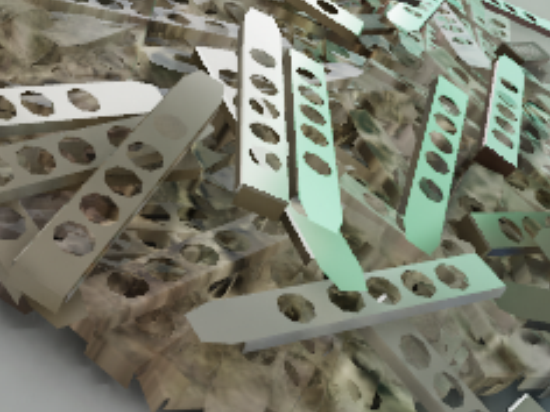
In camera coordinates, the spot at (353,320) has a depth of 27.9 centimeters.
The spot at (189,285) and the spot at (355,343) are 6.3 centimeters apart.
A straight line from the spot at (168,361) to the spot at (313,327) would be 4.4 centimeters long.
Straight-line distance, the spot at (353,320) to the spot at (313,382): 2.2 centimeters.
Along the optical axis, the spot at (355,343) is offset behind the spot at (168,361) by 4.4 centimeters.
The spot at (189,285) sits 26.5 centimeters from the camera.
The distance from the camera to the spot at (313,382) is 28.0 centimeters.
